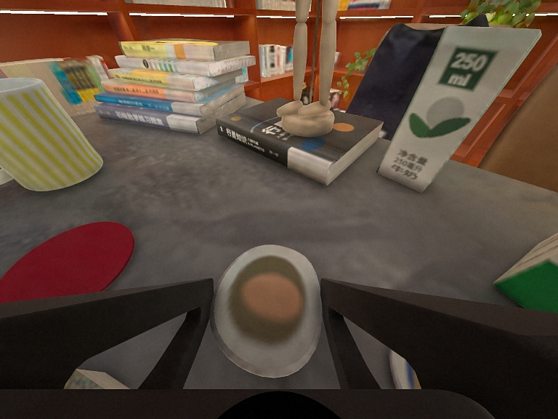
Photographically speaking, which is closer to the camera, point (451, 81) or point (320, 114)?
point (451, 81)

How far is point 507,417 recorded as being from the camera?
19 mm

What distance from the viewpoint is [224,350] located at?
7.4 cm

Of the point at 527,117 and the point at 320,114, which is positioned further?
the point at 527,117

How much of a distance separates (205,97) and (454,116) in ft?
1.180

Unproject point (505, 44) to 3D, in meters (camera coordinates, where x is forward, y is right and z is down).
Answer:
(0.127, 0.156, -0.114)

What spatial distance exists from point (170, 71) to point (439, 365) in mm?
471

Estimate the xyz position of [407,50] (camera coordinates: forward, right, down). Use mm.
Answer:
(611, 428, -527)

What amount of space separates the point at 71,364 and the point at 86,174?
285mm

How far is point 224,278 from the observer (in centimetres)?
9.5

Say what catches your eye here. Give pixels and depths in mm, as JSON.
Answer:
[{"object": "black book", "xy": [265, 135], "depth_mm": 254}, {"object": "white book", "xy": [242, 60], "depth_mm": 377}, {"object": "orange book", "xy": [169, 94], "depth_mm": 323}, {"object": "yellow book", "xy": [132, 74], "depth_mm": 338}]

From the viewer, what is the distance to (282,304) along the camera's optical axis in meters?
0.086

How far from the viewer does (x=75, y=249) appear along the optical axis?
0.507 feet

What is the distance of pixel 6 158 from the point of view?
178mm

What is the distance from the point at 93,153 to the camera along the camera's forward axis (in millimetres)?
233

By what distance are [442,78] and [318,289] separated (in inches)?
8.01

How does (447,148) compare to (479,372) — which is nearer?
(479,372)

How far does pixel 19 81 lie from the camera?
0.646 feet
